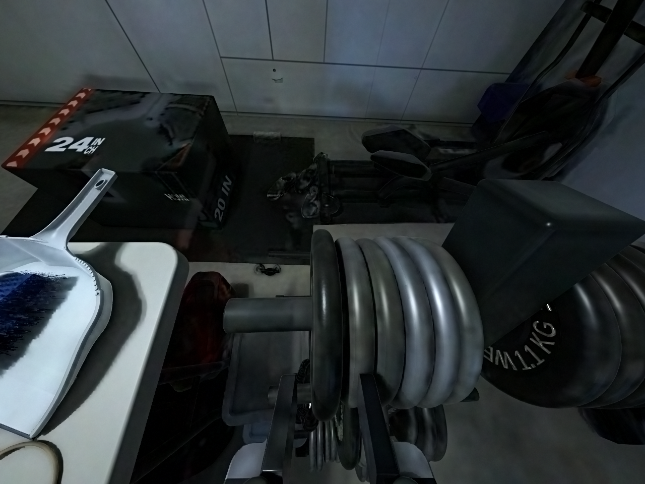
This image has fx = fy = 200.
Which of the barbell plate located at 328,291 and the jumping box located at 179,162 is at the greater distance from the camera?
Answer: the jumping box
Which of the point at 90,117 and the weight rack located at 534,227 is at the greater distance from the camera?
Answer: the point at 90,117
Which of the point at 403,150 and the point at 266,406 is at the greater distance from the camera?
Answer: the point at 403,150
